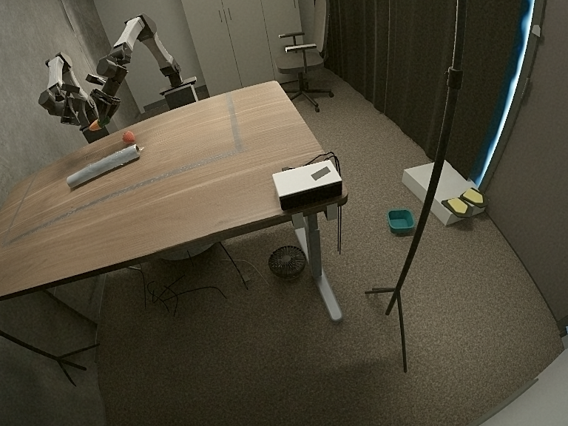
> Is the camera closer to the basket at <397, 217> than to the white box at <305, 180>?
[A] Yes [B] No
[B]
> Depth estimate for the spot at pixel <117, 404>, please.
[A] 2 feet [B] 1 foot [C] 4 feet [D] 6 feet
[C]
> I'd like the distance from the camera to the spot at pixel <341, 269>.
[A] 20 feet [B] 5 feet [C] 10 feet
[B]
> Distance of the white box at <305, 180> relative to the spot at pixel <172, 132>?
[A] 2 feet [B] 4 feet [C] 9 feet [D] 1 foot
[A]
> Let me know the depth of the floor fan at <284, 259>.
[A] 2 feet [B] 5 feet
[B]
> Which is the far one, the spot at pixel <117, 334> or the spot at pixel <172, 132>?
[A] the spot at pixel <172, 132> [B] the spot at pixel <117, 334>
[B]
> What depth would a depth sensor at the camera report for the spot at pixel <330, 178>?
[A] 9 feet [B] 4 feet [C] 1 foot [D] 2 feet
[D]
